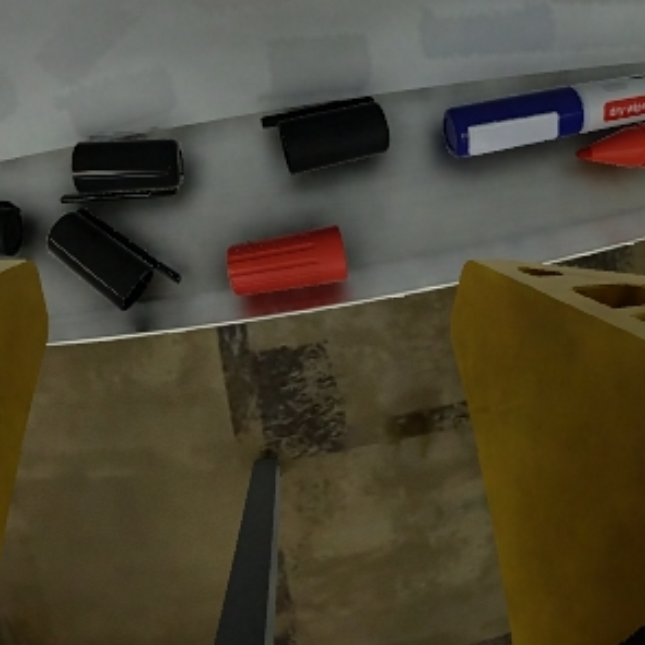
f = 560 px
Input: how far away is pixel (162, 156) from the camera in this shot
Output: Approximately 14.7 cm
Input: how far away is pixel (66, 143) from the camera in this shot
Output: Approximately 15.1 cm
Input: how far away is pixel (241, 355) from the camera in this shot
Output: Approximately 98.6 cm
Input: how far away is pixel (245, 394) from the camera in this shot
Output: Approximately 99.0 cm
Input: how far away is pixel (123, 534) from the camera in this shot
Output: Approximately 99.0 cm
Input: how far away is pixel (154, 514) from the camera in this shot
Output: Approximately 99.1 cm
